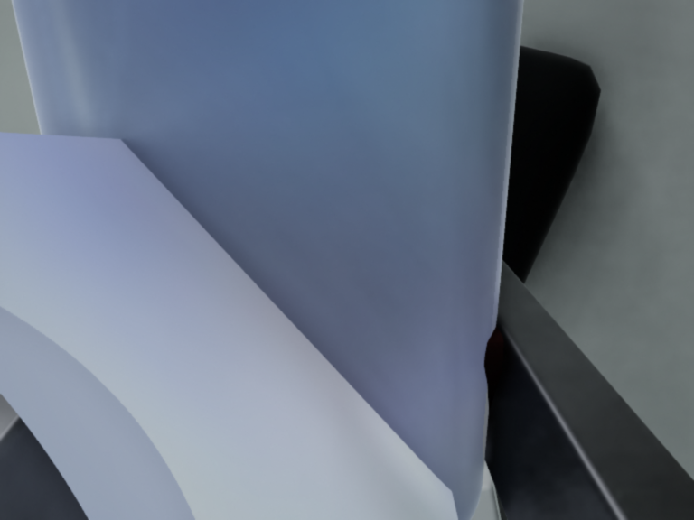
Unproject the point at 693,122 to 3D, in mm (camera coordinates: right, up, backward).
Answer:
(127, 50, -139)

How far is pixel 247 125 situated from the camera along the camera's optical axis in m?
0.030

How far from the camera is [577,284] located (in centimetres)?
15.8

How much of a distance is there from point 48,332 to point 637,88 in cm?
18.9

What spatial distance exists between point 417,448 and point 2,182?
0.129 feet

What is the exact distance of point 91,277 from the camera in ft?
0.058

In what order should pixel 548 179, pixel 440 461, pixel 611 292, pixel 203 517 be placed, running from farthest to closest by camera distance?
pixel 611 292 → pixel 548 179 → pixel 440 461 → pixel 203 517

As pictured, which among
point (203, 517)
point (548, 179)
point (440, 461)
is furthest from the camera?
point (548, 179)

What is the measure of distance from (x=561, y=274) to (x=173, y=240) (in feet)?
0.550

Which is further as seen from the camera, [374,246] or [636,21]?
[636,21]

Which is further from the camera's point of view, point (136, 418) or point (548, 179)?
point (548, 179)

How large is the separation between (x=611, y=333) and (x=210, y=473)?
0.598ft

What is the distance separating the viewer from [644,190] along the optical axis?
0.480 ft

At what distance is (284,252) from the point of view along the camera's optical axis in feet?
0.109

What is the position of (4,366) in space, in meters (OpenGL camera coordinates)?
(-0.013, -0.004, -0.014)

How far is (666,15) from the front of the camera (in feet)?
0.451

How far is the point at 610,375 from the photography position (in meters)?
0.158

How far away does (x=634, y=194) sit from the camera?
0.147 metres

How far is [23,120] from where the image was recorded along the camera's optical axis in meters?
0.247

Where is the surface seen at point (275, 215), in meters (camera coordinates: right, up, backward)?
(-0.006, 0.004, -0.032)

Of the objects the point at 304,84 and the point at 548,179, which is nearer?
the point at 304,84
